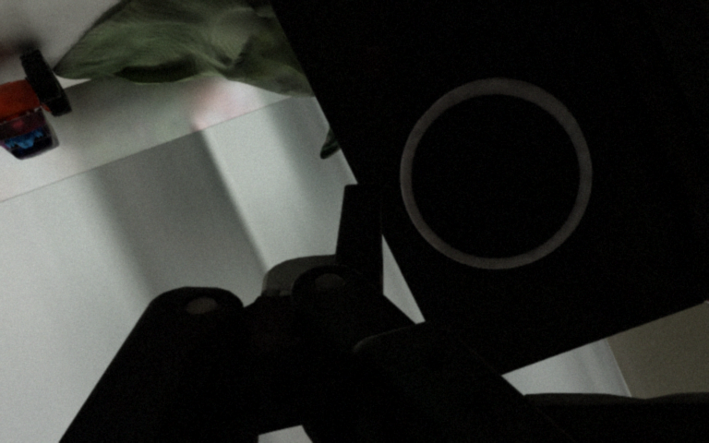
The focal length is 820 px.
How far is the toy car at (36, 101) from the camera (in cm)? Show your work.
True span ≈ 5.9 cm
Endpoints: (36, 47), (36, 156)
Span in pixels = 156 − 47 = 109 px
Distance = focal length × true span ÷ span in pixels = 820 × 5.9 ÷ 109 = 44.4 cm
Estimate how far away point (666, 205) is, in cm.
19.9
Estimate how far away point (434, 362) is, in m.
0.097
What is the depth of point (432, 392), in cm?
9.0
